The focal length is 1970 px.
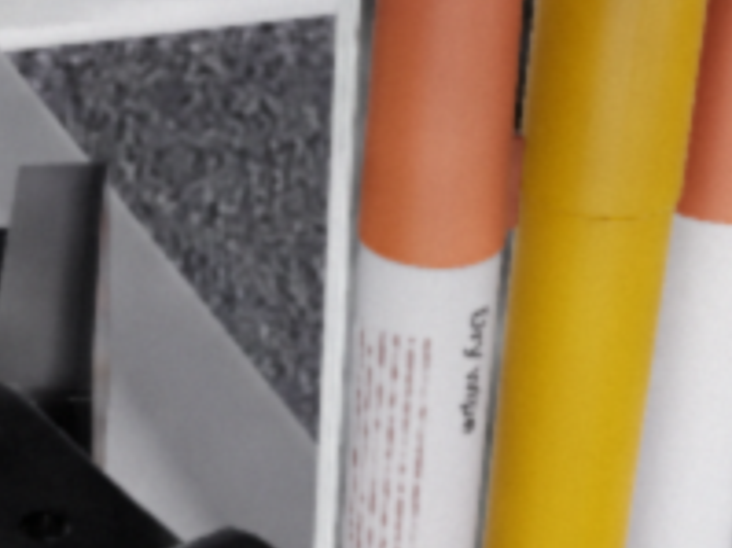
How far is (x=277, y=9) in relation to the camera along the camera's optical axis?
100.0 cm

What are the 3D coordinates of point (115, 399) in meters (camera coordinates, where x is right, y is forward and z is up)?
(-0.075, 0.584, -0.037)

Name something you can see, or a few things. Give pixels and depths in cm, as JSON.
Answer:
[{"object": "white marker", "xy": [410, 535], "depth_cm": 26.4}, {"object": "yellow-orange marker", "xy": [557, 391], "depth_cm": 26.3}]

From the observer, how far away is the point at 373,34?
241 millimetres

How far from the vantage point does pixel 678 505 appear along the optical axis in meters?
0.28

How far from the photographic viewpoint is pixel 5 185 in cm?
71.5

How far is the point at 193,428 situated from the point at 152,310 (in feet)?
0.24

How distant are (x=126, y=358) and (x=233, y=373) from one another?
0.03 metres

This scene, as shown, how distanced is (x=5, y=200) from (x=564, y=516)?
465mm

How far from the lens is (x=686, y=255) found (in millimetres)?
267

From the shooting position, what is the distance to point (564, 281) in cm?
25.6

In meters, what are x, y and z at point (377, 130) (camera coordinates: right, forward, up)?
(0.001, 0.243, 0.018)

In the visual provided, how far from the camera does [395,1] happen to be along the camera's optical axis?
23.4 cm

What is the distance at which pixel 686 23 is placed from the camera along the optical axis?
24.2 cm
